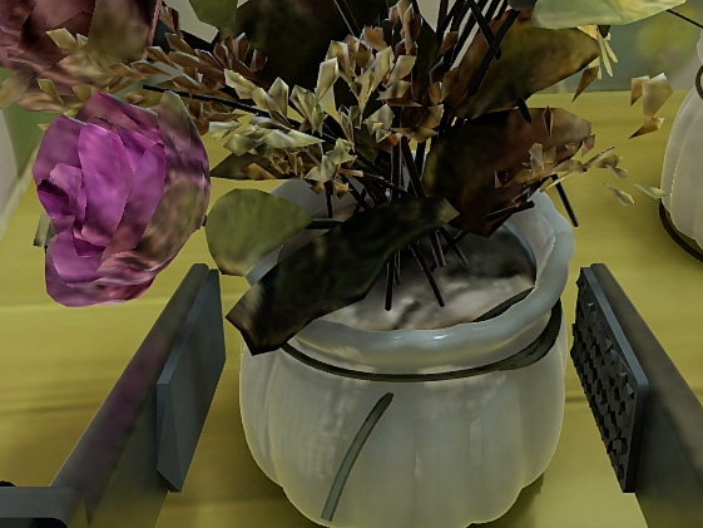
In the plane perpendicular to the gripper's axis, the tool must move to align with the point at (402,281) by 0.1 centimetres to the right and 0.4 centimetres up.
The approach-axis offset between the TCP and the point at (402,281) is 0.9 centimetres.
